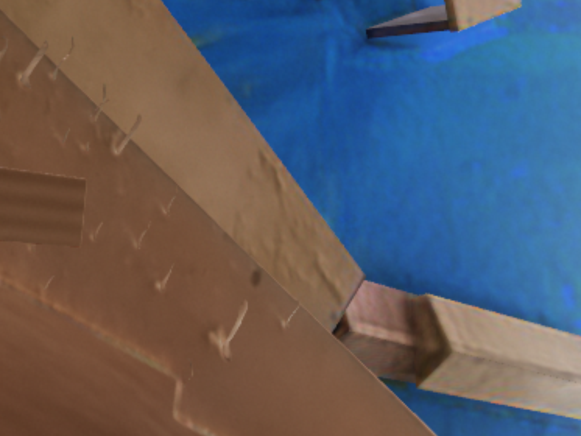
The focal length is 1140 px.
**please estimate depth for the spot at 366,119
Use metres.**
I'd estimate 1.72 meters.

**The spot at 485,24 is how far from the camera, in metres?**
It's 1.95 meters away.

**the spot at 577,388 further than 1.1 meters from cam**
Yep.

